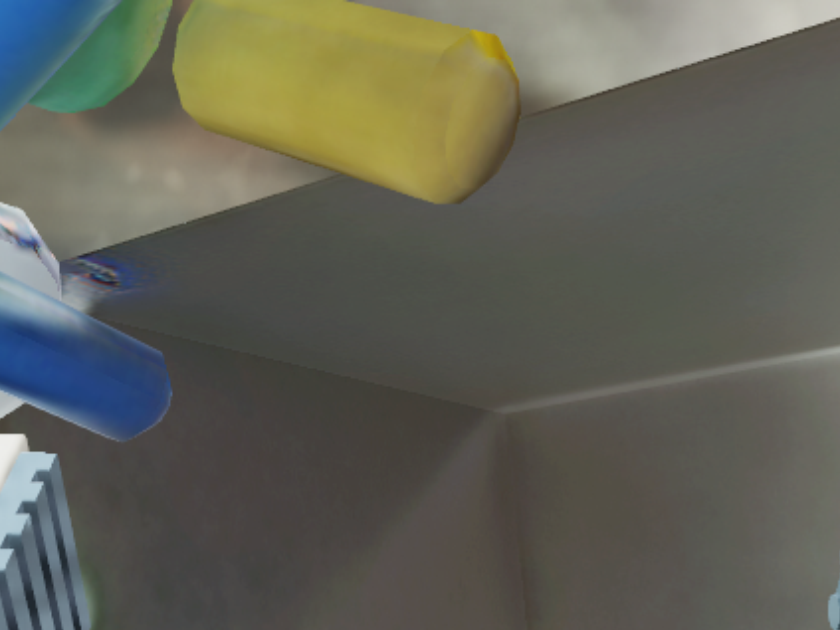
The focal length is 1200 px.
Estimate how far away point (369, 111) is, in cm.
26.5
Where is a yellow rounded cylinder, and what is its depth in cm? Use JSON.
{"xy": [385, 90], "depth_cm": 26.2}
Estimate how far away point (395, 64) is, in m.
0.262
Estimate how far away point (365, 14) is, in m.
0.275
